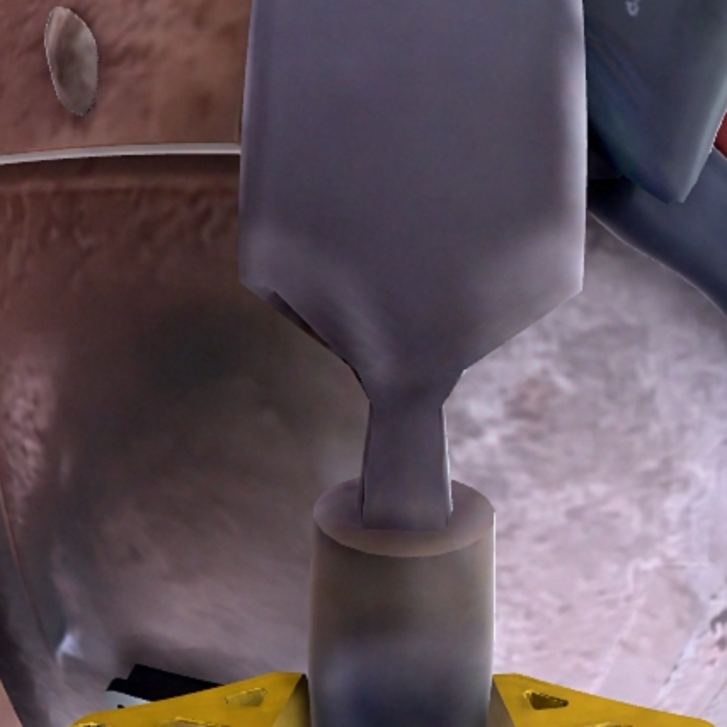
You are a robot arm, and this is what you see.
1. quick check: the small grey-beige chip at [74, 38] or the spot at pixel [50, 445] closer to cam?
The small grey-beige chip at [74, 38].
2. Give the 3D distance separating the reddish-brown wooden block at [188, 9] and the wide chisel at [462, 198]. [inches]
Approx. 5.6 inches.
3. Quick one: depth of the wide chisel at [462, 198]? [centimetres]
Approx. 5.5 centimetres.
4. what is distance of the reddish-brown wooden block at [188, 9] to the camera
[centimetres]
Approx. 13.6 centimetres.
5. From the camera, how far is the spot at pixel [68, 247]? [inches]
Approx. 7.4 inches.
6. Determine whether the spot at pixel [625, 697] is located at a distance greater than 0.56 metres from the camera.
No.
